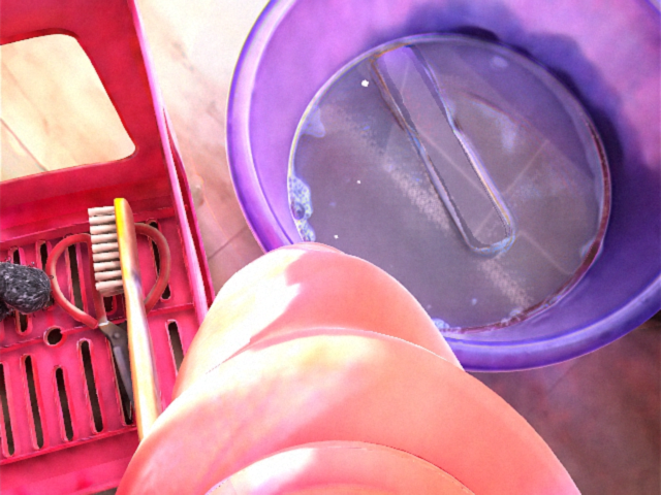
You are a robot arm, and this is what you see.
Measured from the camera, is pixel x=657, y=255 farther than pixel x=527, y=35? (yes/no) No.
Which lies at the greater depth: pixel x=19, y=330 or pixel x=646, y=267? Reply in plain English. Pixel x=19, y=330 is the farther one.
From where this photo was taken, how far away is the scrub brush @ x=118, y=244? Round it. Reply in plain English. Looks like 55 cm.
I'd like the distance from the camera to pixel x=212, y=374. Round it. Reply in plain English. The camera is 12 cm from pixel x=212, y=374.
Is it the case that pixel x=362, y=440 lies farther from the camera than pixel x=101, y=14? (yes/no) No.
Pixel x=657, y=255 from the scrub brush @ x=118, y=244, distance? Round it. Reply in plain English. Around 43 cm.
